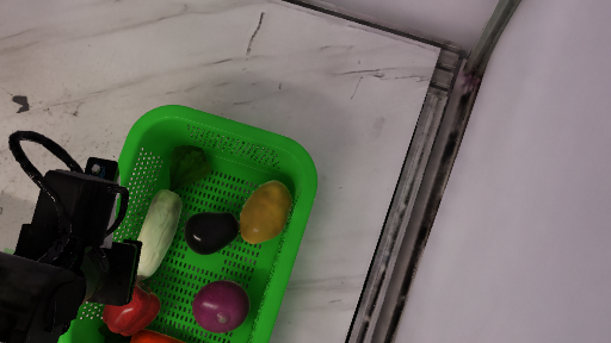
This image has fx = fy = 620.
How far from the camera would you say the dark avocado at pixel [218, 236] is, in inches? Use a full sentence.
The z-distance from the camera to the dark avocado at pixel [218, 236] is 33.1 inches.
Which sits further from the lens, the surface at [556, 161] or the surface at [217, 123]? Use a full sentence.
Comparing how far the surface at [217, 123] and the surface at [556, 161] are from the camera, the farther is the surface at [217, 123].
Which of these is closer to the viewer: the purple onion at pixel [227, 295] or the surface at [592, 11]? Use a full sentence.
Between the purple onion at pixel [227, 295] and the surface at [592, 11], the one closer to the camera is the surface at [592, 11].
